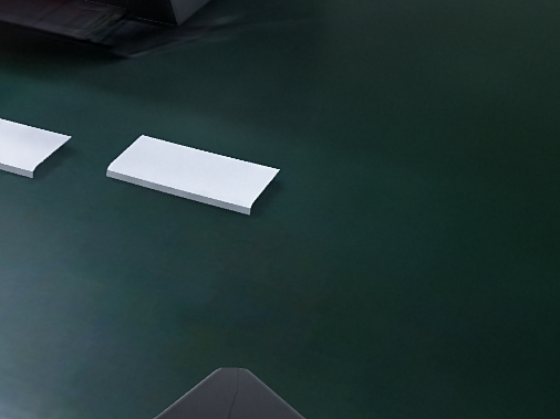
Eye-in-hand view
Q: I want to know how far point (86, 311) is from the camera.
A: Looks like 22.0 centimetres.
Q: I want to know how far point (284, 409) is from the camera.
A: Looks like 9.4 centimetres.
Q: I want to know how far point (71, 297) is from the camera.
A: Looks like 22.3 centimetres.
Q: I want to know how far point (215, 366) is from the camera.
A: Looks like 20.7 centimetres.
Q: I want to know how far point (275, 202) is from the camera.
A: Looks like 25.7 centimetres.
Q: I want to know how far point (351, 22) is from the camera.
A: Looks like 35.2 centimetres.
